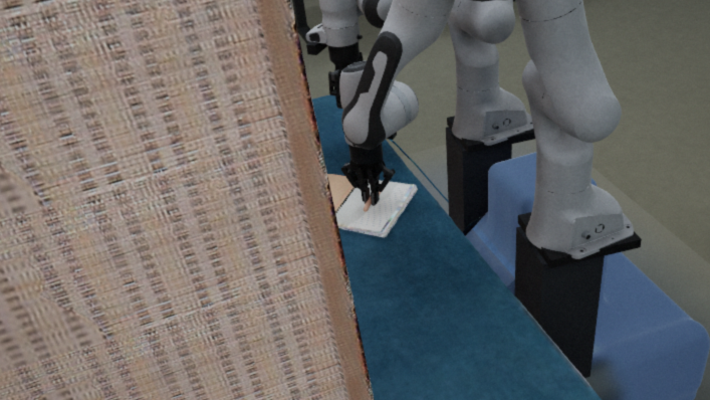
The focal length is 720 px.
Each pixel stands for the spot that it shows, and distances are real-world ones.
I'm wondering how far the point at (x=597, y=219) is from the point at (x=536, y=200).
Approx. 0.4 feet

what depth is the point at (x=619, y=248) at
Approx. 5.0 feet

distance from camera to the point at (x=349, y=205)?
Approx. 5.8 feet

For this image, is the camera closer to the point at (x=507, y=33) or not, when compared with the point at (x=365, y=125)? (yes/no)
No

